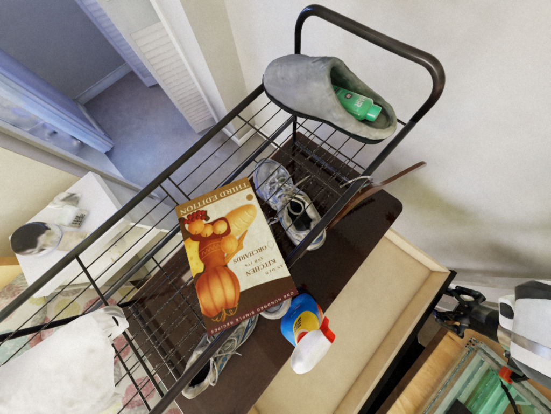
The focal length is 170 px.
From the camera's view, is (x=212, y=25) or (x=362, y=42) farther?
(x=212, y=25)

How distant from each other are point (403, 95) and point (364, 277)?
642 mm

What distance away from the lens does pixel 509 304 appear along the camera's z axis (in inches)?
15.60

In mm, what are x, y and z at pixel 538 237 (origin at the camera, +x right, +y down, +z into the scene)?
(891, 105, 586)

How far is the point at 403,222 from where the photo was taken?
1.06 metres

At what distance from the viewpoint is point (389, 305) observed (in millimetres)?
617

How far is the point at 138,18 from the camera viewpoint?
923mm

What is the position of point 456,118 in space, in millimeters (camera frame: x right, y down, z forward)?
(538, -264, 517)

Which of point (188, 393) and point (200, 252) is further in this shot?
point (188, 393)

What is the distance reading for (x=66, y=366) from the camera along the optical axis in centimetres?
23.5

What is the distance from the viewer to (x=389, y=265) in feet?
2.14

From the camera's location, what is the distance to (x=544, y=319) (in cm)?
30.2

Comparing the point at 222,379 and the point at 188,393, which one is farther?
the point at 222,379

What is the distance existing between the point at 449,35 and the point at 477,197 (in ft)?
1.78

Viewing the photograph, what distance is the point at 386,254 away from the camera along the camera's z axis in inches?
26.09

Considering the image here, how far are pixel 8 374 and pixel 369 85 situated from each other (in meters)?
1.05

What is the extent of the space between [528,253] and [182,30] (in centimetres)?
179.7
